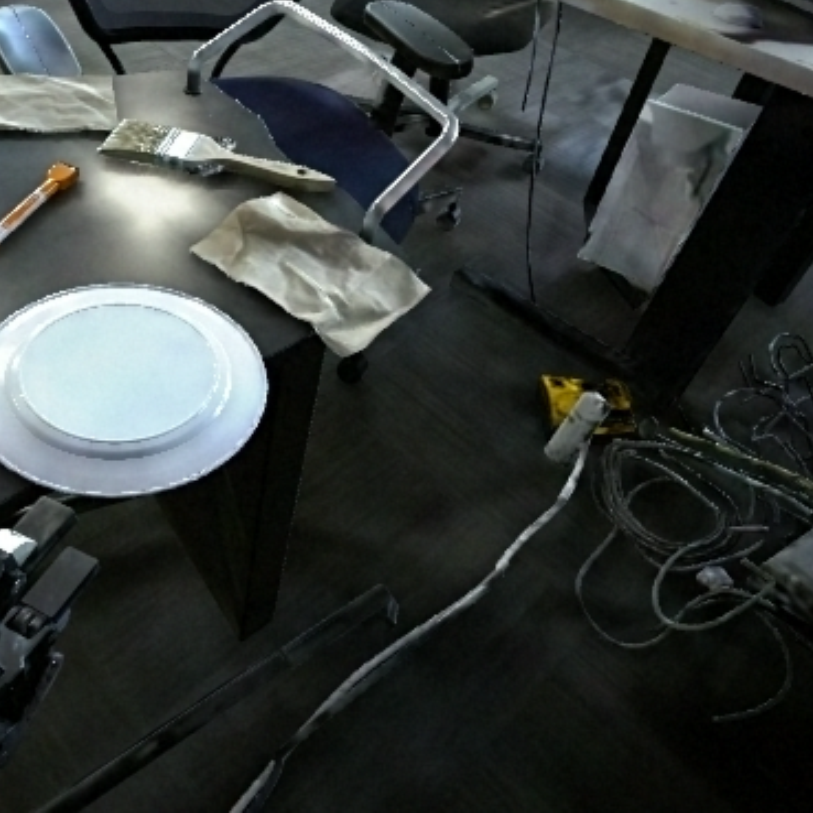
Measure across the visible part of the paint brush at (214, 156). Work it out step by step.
Physical size ≈ 20.3 cm
Edges: (108, 136), (334, 179)
Size in pixels = √((334 - 108)² + (179 - 136)²) = 230 px
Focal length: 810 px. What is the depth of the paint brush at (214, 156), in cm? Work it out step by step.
Depth = focal length · physical size / size in pixels = 810 · 20.3 / 230 = 71.5 cm
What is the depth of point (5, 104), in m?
0.744
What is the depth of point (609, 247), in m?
1.646
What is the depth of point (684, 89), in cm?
159.2
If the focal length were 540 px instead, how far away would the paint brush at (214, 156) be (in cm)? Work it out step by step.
Depth = focal length · physical size / size in pixels = 540 · 20.3 / 230 = 47.7 cm
